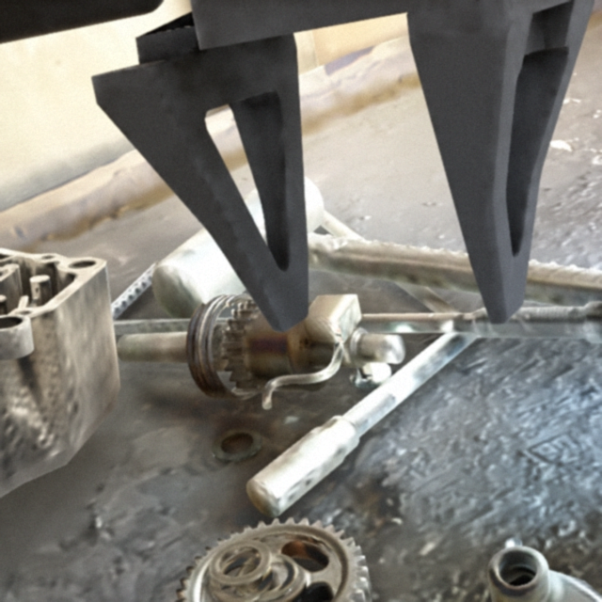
- the silver socket bar at pixel column 324, row 449 camera depth: 18.4 inches
- the dark washer at pixel column 251, row 451 vs the washers at pixel column 261, row 596 nearer: the washers
- the washers at pixel column 261, row 596 ↔ the dark washer at pixel column 251, row 451 distance: 4.0 inches
- the small steel washer at pixel column 247, row 578 distance from lens: 16.0 inches
- the kick start shaft at pixel column 304, row 351 distance to camera: 19.8 inches
- depth to pixel column 236, row 567: 16.4 inches
- direct distance the small steel washer at pixel column 247, row 578–the kick start shaft at pixel column 304, row 351: 4.8 inches
